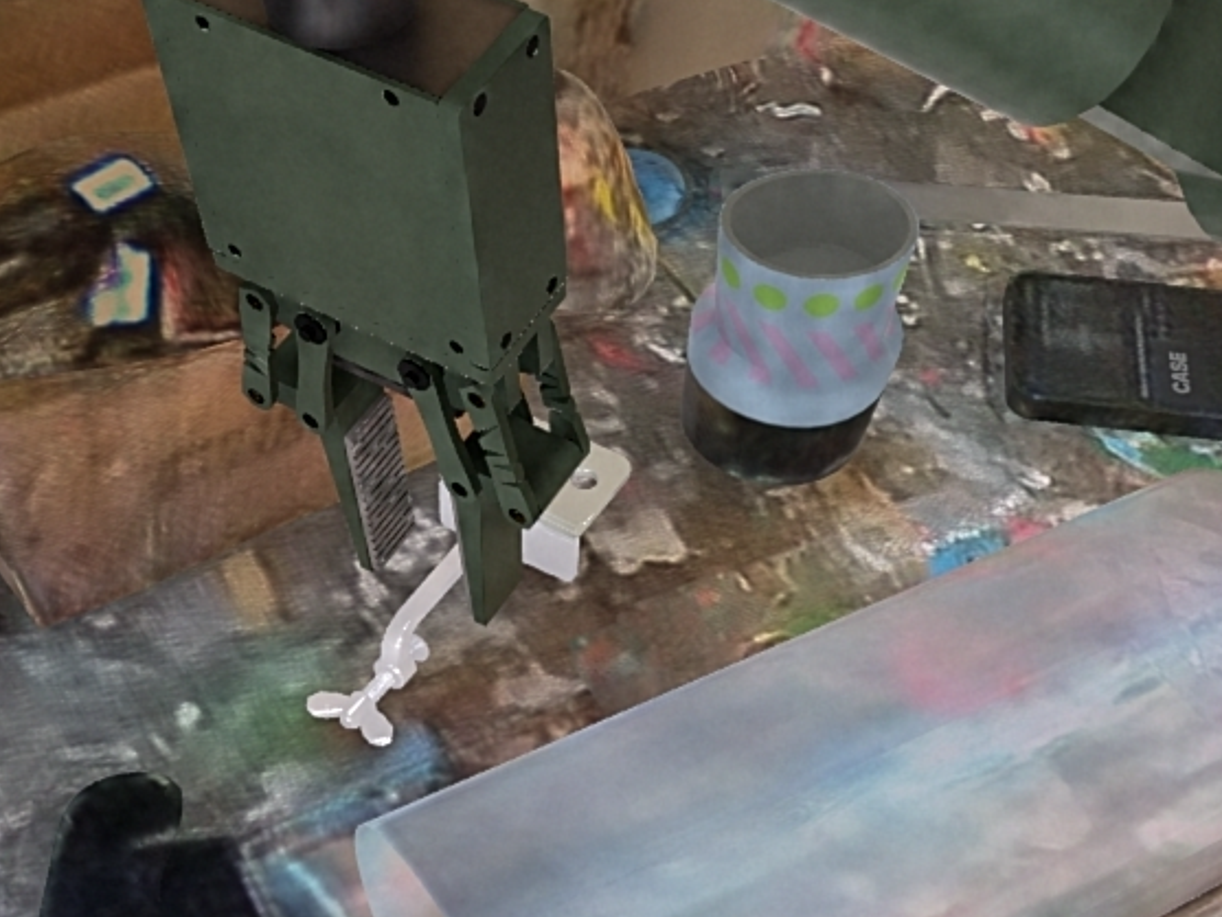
[request] I need the length of the pale blue container at pixel (797, 417). Reply in plain English.
[reply] About 4.5 inches.
[request] For a 2 inches opening, is the pale blue container at pixel (797, 417) narrow enough?
[reply] No
[request] What is the distance between the pale blue container at pixel (797, 417) and the clear plastic sheet roll at pixel (874, 746), measured point to point? Reply in plain English.
[reply] My estimate is 7.6 inches.
[request] Distance of the clear plastic sheet roll at pixel (874, 746) from the lens? Reply in plain English.
[reply] 22.3 inches or so.
[request] How far into the scene is the pale blue container at pixel (797, 417), counting from the camera? Reply in plain English.
[reply] 28.4 inches, roughly.
